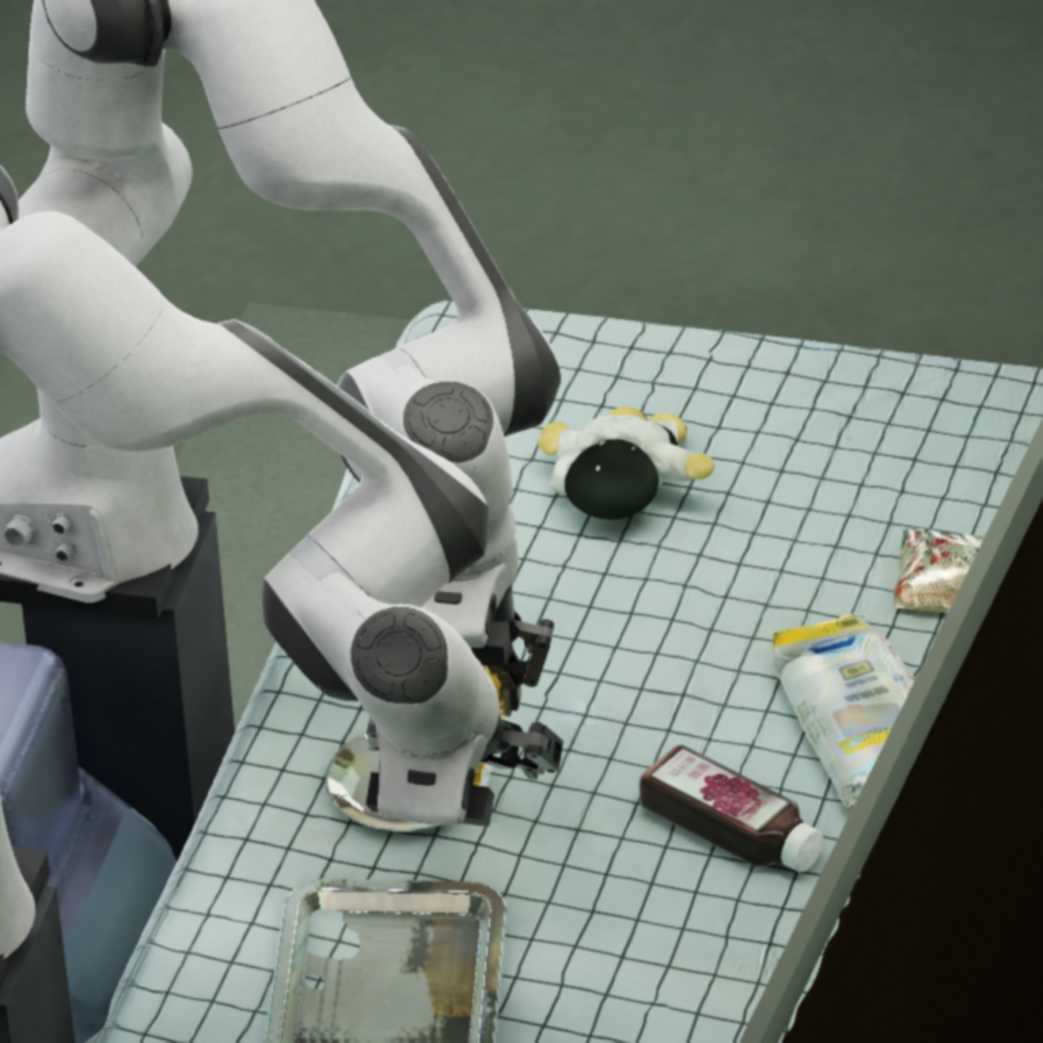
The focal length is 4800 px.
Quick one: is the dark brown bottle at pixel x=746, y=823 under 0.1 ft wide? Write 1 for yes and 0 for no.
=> 0
